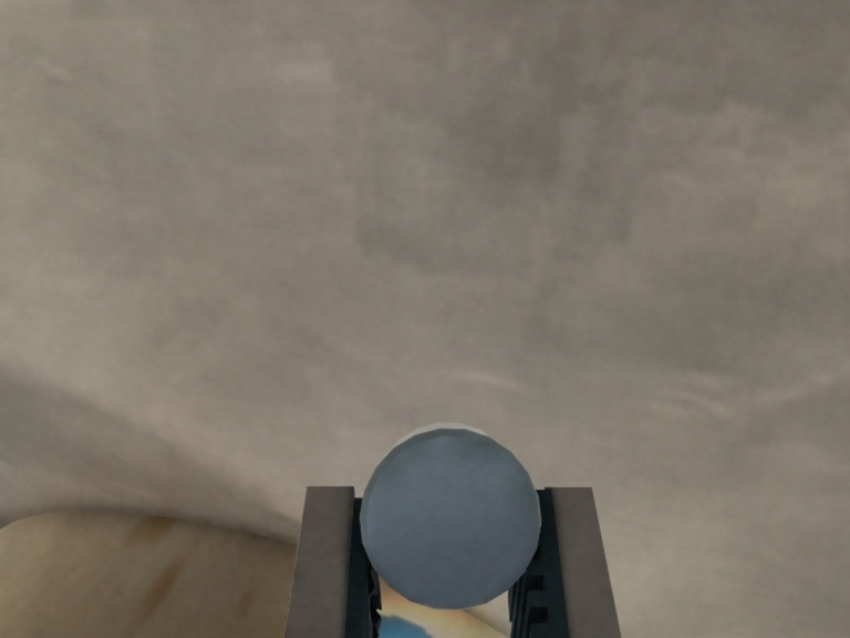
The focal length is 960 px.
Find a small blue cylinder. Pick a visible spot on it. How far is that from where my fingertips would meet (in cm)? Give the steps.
Where the fingertips would meet: pixel (448, 546), depth ≈ 12.6 cm
Small blue cylinder: pixel (438, 483), depth ≈ 10.9 cm
Forward = object depth - fingertip depth = 10.9 - 12.6 = -1.7 cm
Right of the fingertips ≈ -0.1 cm
Down from the fingertips ≈ -1.1 cm
Total distance = sqrt(forward^2 + right^2 + down^2) = sqrt((-1.7)^2 + (-0.1)^2 + (-1.1)^2) = 2.0 cm
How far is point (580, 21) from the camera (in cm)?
11.3
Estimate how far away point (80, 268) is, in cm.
17.7
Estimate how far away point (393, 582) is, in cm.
10.9
